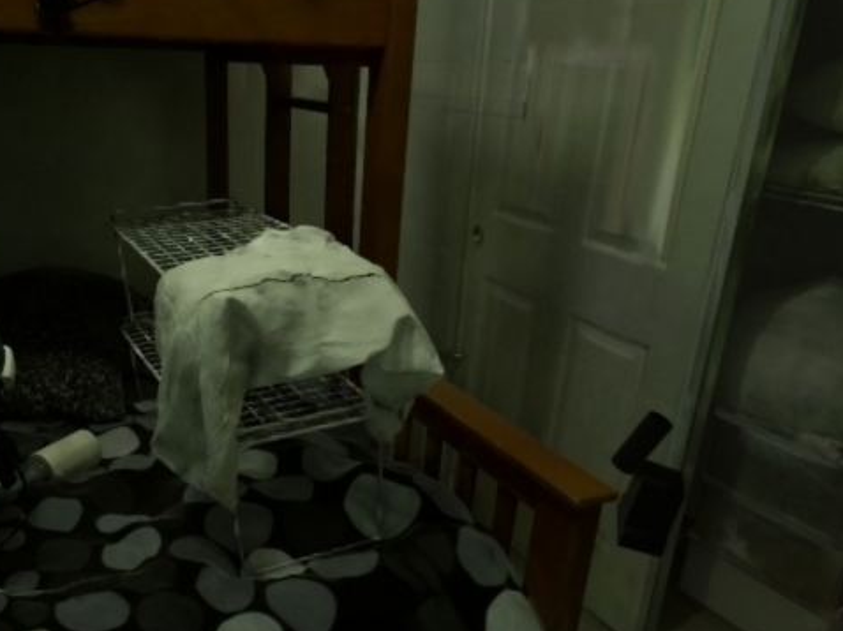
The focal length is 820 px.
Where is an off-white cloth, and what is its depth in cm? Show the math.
Position in the image: (290, 334)
Edges: (158, 410), (405, 298)
Size in the image = sqrt((405 - 158)^2 + (410 - 298)^2) = 271 px
Actual size ≈ 33.1 cm
Distance from the camera = focal length * actual size / size in the image = 820 * 33.1 / 271 = 100.2 cm
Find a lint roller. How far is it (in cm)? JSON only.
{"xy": [60, 462], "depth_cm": 125.3}
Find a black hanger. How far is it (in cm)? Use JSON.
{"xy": [50, 0], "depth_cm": 104.9}
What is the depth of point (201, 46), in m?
2.09
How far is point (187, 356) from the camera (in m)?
0.96
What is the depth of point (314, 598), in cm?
102.7
